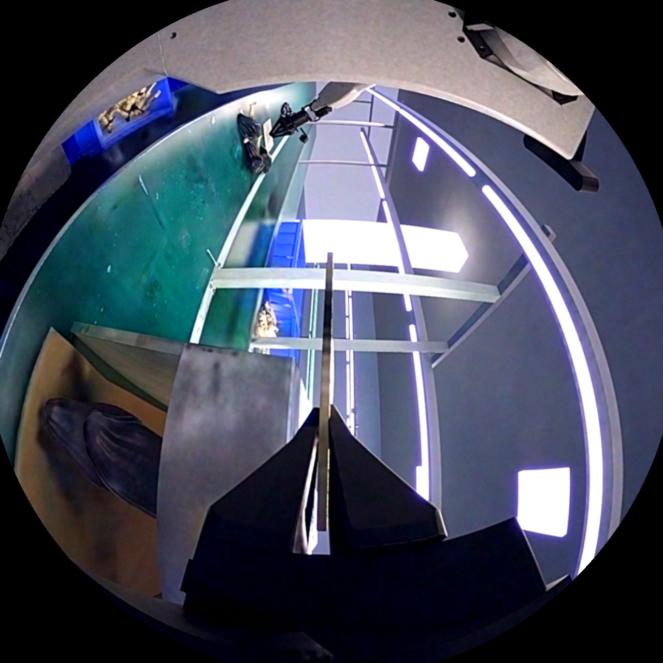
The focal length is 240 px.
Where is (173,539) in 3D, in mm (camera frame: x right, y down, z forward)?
(-116, 153, 99)

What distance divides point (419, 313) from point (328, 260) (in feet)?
4.356

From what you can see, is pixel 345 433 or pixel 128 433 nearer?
pixel 345 433

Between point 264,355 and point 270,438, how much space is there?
0.067 metres

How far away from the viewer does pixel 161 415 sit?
1.194 feet

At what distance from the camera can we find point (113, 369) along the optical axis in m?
0.255

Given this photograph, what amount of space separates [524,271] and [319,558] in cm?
79.1

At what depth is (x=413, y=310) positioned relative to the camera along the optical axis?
1.370m

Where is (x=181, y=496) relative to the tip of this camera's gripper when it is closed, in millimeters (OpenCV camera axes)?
(-105, 80, 10)

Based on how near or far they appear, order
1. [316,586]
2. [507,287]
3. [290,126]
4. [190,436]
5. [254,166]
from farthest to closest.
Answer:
[254,166]
[290,126]
[507,287]
[190,436]
[316,586]

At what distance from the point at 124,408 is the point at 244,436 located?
0.294 m

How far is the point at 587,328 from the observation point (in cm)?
27.7

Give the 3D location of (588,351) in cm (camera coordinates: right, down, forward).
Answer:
(49.6, 3.9, 26.7)

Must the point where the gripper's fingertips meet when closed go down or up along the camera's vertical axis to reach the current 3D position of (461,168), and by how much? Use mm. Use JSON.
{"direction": "up", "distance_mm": 676}

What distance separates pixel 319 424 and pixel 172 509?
0.150 meters

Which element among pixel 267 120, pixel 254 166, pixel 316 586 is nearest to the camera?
pixel 316 586

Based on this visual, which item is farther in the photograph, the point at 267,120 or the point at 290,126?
the point at 267,120

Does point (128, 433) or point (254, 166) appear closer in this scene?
point (128, 433)

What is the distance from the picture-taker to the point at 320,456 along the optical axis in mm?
80

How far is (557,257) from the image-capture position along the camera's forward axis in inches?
14.46

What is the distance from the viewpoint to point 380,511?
3.7 centimetres

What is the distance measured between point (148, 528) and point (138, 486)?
6.92 inches

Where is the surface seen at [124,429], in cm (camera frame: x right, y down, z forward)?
(-28.1, 13.3, 21.9)

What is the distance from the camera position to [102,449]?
0.170 m

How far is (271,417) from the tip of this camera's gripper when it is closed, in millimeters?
69

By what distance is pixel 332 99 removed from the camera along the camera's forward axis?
0.558m

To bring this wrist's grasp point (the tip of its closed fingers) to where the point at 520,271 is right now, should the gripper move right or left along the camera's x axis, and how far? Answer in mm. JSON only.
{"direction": "right", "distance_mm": 561}
